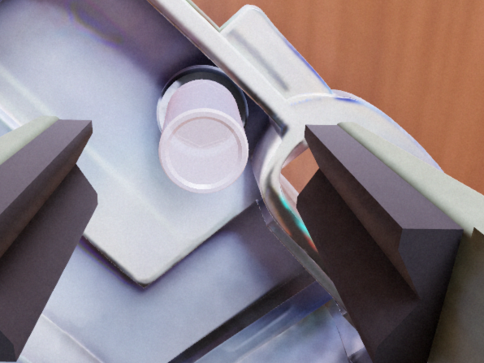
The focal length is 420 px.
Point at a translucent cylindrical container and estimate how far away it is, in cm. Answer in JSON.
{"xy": [208, 114], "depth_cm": 11.5}
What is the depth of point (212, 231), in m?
0.197
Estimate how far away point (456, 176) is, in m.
0.249
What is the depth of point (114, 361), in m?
0.253
